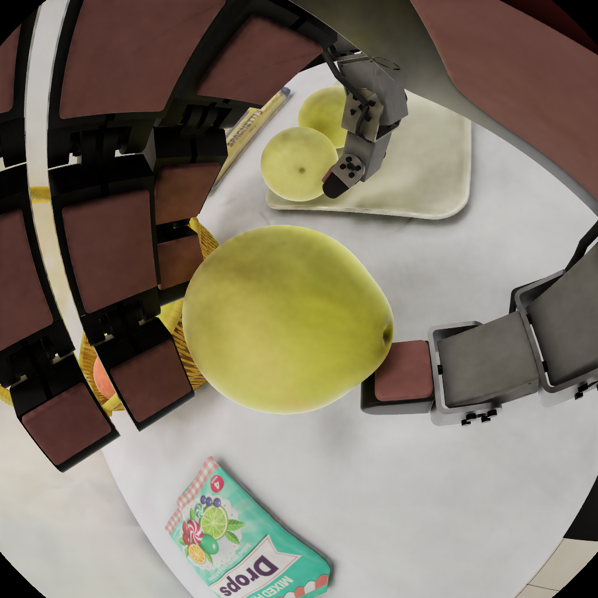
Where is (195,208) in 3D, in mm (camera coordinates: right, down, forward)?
(-42, -37, 101)

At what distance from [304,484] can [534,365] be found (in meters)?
0.176

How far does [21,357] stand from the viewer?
0.147 feet

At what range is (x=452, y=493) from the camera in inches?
4.79

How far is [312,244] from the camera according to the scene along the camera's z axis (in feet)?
0.266

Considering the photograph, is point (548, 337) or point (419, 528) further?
point (419, 528)

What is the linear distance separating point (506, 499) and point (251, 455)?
19.8 centimetres

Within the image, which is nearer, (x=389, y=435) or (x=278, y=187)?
(x=389, y=435)

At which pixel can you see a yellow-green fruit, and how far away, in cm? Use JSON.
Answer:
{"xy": [305, 148], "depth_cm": 20.2}

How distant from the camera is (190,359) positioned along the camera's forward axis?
0.666 feet

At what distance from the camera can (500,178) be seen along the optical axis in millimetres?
176

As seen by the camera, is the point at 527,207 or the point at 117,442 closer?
the point at 527,207

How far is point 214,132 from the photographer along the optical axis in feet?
0.263

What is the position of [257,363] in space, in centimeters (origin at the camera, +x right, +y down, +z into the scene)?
(-1.1, 1.8, 7.2)

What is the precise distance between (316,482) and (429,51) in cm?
22.2

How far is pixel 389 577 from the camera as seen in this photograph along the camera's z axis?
0.110 m

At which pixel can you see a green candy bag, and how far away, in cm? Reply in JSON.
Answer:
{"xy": [222, 509], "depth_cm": 16.8}

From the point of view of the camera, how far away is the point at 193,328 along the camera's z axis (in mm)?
82

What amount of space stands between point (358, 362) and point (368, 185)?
21.5 centimetres
